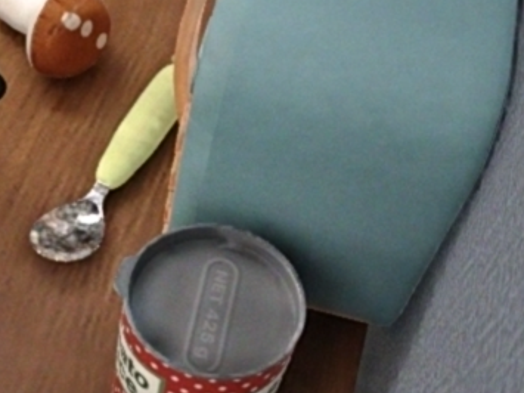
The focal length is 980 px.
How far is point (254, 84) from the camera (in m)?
0.34
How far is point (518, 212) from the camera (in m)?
0.28
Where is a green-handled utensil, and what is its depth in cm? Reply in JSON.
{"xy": [157, 117], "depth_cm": 48.8}
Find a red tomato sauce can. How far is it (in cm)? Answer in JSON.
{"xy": [194, 355], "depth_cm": 34.6}
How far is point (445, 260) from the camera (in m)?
0.36
